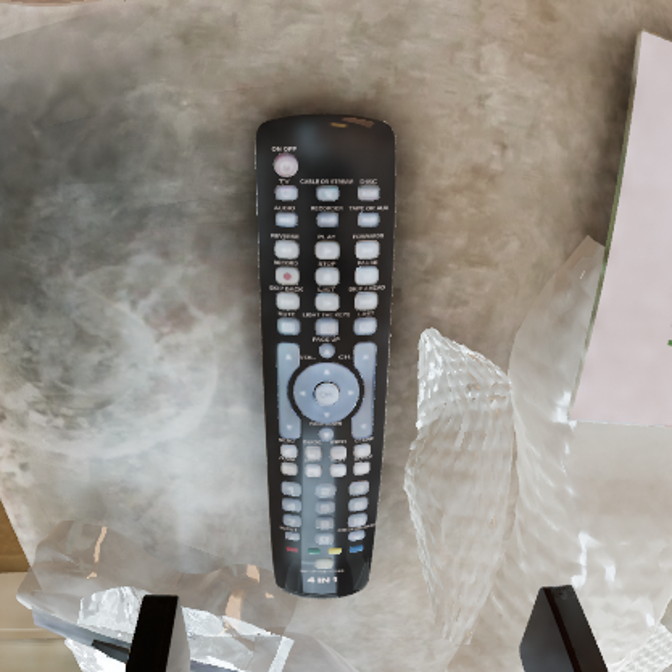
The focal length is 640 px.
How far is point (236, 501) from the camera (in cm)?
30.2
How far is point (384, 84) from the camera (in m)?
0.21
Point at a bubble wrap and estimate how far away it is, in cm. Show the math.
Position in the image: (472, 439)
Endpoints: (439, 634), (471, 351)
Span in the image = sqrt((471 - 439)^2 + (634 - 351)^2) = 285 px
Actual span ≈ 11.6 cm
Depth = focal length * actual span / span in the image = 640 * 11.6 / 285 = 26.0 cm
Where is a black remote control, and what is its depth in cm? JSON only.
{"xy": [329, 200], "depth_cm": 21.2}
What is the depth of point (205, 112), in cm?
21.3
